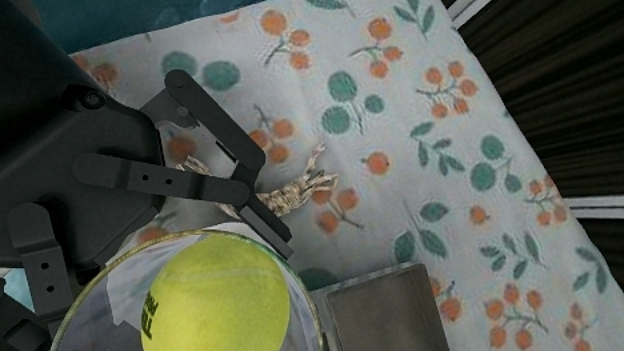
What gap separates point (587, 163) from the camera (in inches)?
24.11

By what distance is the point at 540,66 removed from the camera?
582mm

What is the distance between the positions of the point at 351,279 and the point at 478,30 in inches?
26.71

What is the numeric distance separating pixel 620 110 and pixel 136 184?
77.2 centimetres

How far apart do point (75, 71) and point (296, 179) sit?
17.2cm

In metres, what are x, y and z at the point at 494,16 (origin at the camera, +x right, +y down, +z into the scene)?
(0.380, -0.342, 0.596)

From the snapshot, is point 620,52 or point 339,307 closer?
point 339,307

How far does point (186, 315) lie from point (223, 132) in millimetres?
77

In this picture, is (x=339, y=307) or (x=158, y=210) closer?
(x=158, y=210)

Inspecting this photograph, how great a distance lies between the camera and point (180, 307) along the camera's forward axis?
8.6 centimetres

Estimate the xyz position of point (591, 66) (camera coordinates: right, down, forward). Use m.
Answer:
(0.501, -0.199, 0.525)

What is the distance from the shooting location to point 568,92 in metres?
0.571

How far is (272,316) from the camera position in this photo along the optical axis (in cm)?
9.9

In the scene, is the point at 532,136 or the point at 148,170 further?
the point at 532,136

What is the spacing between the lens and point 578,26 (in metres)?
0.511

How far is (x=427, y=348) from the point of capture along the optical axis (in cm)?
23.2

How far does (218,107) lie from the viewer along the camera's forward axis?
0.113 metres
